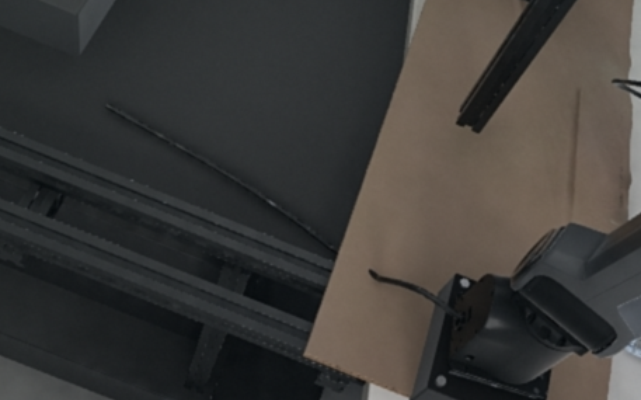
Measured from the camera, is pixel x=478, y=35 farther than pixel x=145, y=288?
yep
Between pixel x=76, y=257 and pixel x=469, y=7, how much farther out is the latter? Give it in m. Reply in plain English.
Compared with pixel x=76, y=257, pixel x=469, y=7 is farther from the lens by 0.287 m.
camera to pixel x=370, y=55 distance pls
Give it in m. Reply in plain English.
The z-distance from the camera to pixel x=370, y=55 is 0.996 m.
